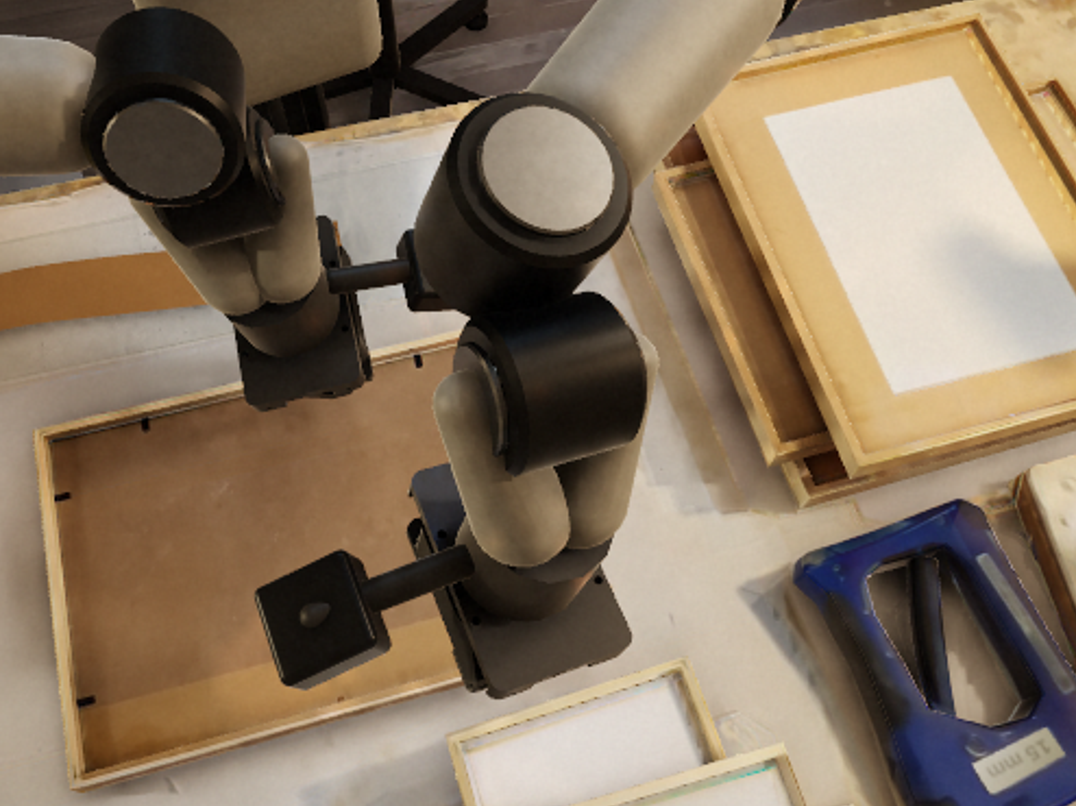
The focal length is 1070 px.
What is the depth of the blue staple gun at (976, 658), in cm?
63.1
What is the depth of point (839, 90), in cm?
76.4
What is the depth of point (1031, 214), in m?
0.72
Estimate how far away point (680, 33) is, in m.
0.38
